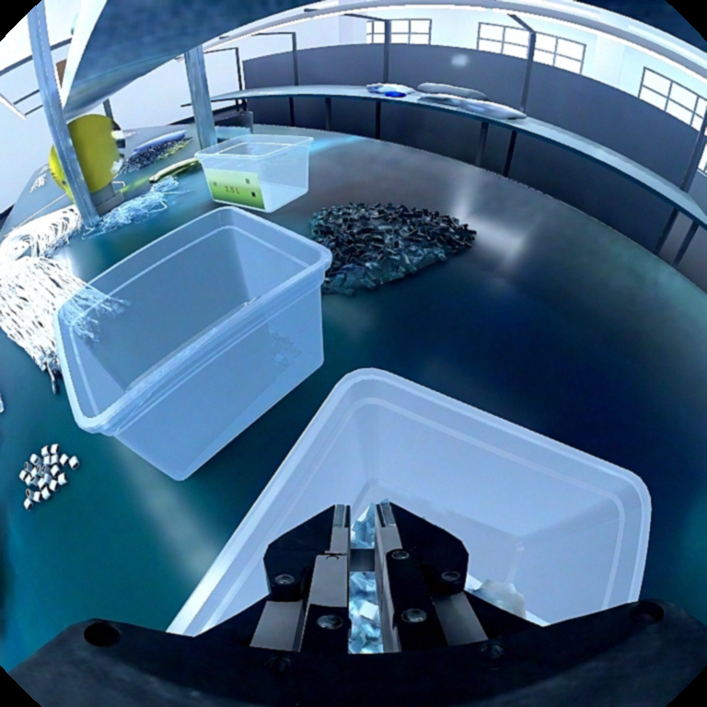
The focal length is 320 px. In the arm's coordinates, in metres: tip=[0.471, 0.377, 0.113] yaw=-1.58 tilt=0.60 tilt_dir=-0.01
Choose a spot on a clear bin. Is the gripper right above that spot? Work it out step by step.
Clear bin: pixel (210, 375)
Spot straight below the gripper: (358, 556)
Error right in the picture ≈ -0.095 m
Error up in the picture ≈ 0.098 m
Picture right, in the arm's axes = (cos(yaw), sin(yaw)) = (cos(-1.58), sin(-1.58)) = (-0.009, -1.000)
Picture up, in the arm's axes = (-sin(yaw), cos(yaw)) = (1.000, -0.009)
Move = error right × picture right + error up × picture up = -0.095 × (-0.009, -1.000) + 0.098 × (1.000, -0.009) = (0.099, 0.094) m
Goal = tip + move = (0.471, 0.377) + (0.099, 0.094) = (0.570, 0.471) m
Distance to move = √(0.099² + 0.094²) = 0.137 m
Lined up (within 0.02 m)? 0.137 ≥ 0.02, so no
